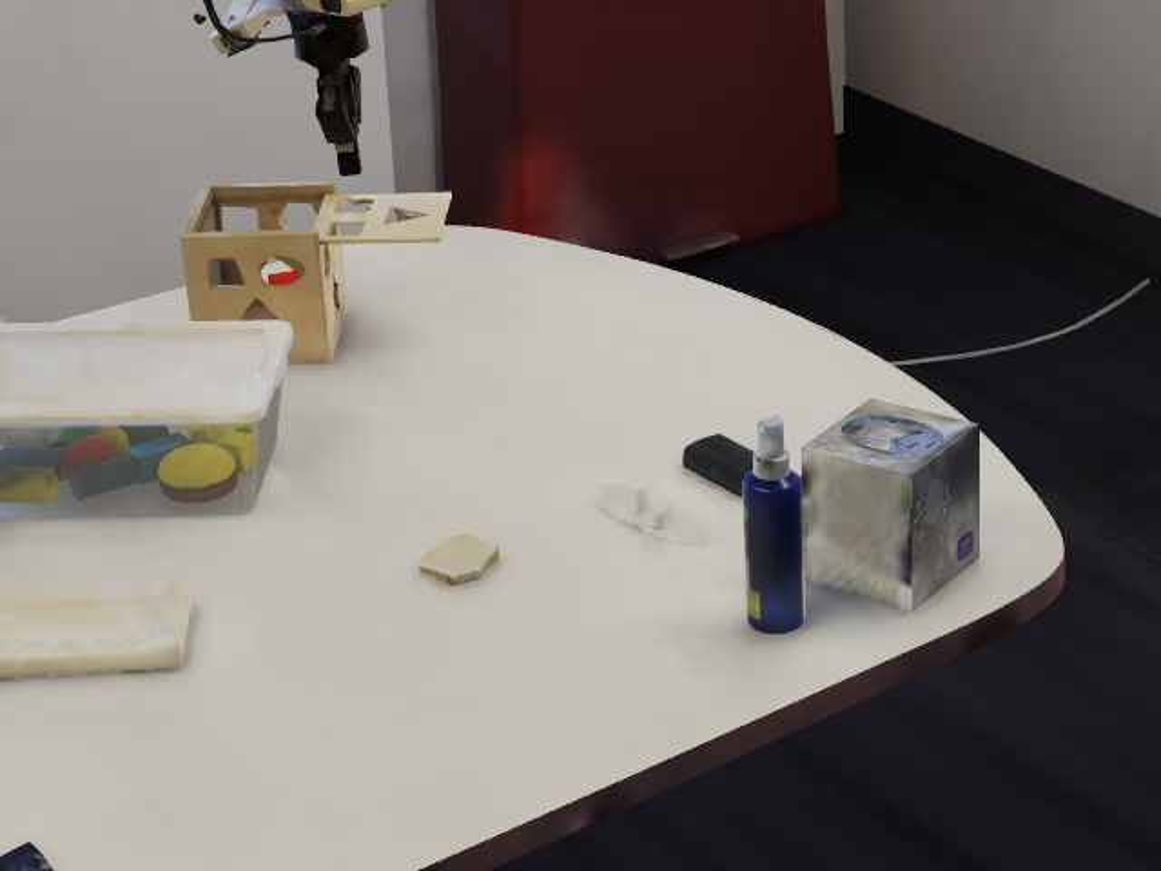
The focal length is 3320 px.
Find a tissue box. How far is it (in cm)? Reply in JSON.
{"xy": [907, 479], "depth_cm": 278.0}
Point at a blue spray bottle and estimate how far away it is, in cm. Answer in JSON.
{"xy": [762, 516], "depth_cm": 276.0}
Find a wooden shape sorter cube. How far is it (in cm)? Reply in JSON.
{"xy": [205, 245], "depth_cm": 330.6}
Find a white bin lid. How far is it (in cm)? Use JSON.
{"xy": [51, 387], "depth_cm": 306.2}
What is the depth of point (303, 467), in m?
3.146
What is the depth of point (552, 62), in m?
5.185
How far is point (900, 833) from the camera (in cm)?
388.9
